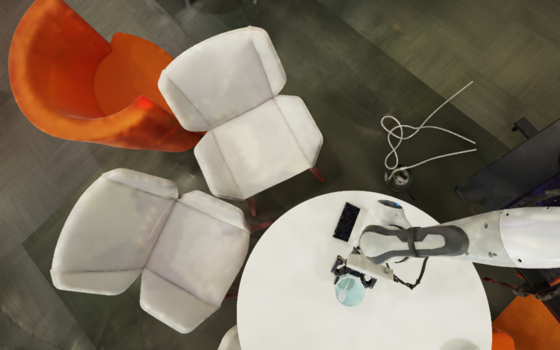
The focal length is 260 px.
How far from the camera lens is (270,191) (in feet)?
5.920

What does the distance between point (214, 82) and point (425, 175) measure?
4.748 feet

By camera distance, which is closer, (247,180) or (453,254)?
(453,254)

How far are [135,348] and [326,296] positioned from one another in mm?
1536

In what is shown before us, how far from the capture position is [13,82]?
1.228 metres

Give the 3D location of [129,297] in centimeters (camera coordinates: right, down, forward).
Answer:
(-103.9, 84.9, 177.9)

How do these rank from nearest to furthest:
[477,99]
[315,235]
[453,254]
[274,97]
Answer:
[453,254] → [315,235] → [274,97] → [477,99]

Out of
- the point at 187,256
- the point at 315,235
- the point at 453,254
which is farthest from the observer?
the point at 187,256

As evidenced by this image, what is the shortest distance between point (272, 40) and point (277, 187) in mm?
1147

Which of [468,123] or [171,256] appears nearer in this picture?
[171,256]

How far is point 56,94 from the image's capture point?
1.327 m

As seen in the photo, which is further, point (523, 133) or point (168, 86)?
point (523, 133)

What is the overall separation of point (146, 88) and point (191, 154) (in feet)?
1.778

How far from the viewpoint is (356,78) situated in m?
1.876

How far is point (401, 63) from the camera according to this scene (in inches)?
73.31

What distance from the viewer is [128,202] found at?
1.149m

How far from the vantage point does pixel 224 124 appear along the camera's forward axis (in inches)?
56.51

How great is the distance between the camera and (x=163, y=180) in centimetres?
120.2

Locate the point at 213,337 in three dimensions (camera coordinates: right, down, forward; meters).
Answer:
(-0.435, 1.066, 1.685)

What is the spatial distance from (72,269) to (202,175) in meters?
0.955

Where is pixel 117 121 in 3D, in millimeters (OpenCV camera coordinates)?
(-716, -237, 1131)

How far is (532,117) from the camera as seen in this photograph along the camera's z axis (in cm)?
171.3

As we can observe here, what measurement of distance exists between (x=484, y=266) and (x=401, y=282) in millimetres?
1279
